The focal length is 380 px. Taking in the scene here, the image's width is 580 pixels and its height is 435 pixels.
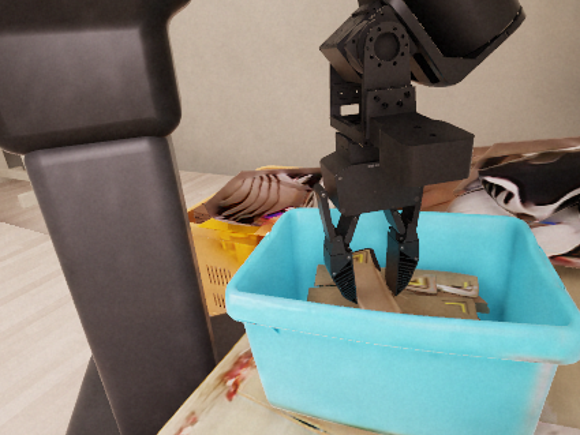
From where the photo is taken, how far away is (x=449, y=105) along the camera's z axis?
203.4 cm

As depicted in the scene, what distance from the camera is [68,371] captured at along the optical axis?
128.3cm

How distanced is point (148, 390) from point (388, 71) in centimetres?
62.1

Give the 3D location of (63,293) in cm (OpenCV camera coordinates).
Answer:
(-98.5, 32.5, 171.1)

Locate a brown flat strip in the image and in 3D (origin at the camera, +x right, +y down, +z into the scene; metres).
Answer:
[466, 284], at (0.218, 0.080, 0.463)

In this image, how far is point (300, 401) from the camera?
42.5 cm

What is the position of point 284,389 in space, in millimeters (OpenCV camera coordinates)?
(-5, 185, 424)

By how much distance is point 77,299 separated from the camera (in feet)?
1.845

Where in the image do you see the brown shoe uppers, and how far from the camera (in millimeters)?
(242, 194), 1114 millimeters

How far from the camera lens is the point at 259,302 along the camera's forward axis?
13.88 inches

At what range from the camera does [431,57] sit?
11.28 inches

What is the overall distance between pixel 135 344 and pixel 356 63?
0.539 metres

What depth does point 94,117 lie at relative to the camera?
1.529 feet

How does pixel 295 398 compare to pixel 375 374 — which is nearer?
pixel 375 374

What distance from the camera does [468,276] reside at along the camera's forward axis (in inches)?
18.77

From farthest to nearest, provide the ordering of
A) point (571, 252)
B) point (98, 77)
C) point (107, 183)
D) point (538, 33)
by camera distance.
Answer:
point (538, 33) → point (571, 252) → point (107, 183) → point (98, 77)

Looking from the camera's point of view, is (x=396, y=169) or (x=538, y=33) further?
(x=538, y=33)

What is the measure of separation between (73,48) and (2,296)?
1.750m

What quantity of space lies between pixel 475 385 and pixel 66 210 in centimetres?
51.2
